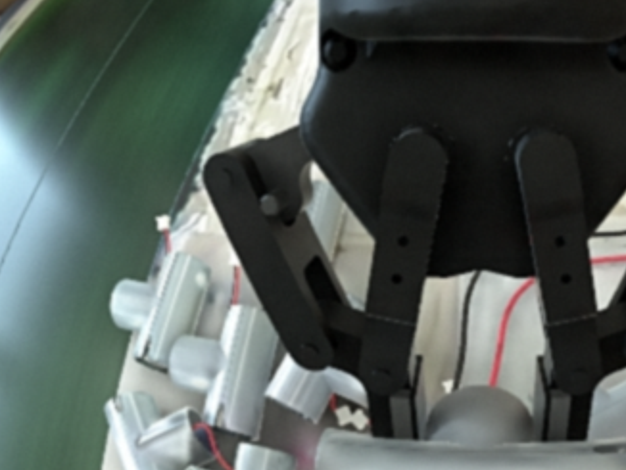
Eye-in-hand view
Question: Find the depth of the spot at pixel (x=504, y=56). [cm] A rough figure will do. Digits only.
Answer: 10

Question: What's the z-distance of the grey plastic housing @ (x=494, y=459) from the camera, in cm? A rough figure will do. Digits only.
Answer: 11

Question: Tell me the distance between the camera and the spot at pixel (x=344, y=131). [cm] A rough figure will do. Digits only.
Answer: 12

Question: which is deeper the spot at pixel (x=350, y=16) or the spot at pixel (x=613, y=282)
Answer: spot at pixel (x=613, y=282)

